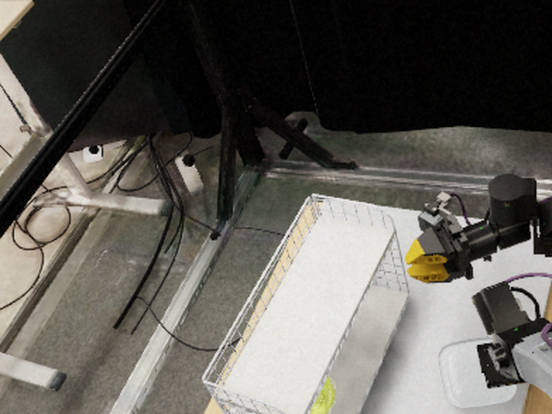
- pixel [374, 27] vs the white wire rack at [333, 312] closest: The white wire rack at [333, 312]
- camera range to pixel [153, 310]: 2.43 m
- pixel [150, 153] depth (from camera): 3.00 m
- distance from camera to pixel [185, 208]: 2.72 m
- pixel [442, 164] depth from viewpoint: 2.52 m
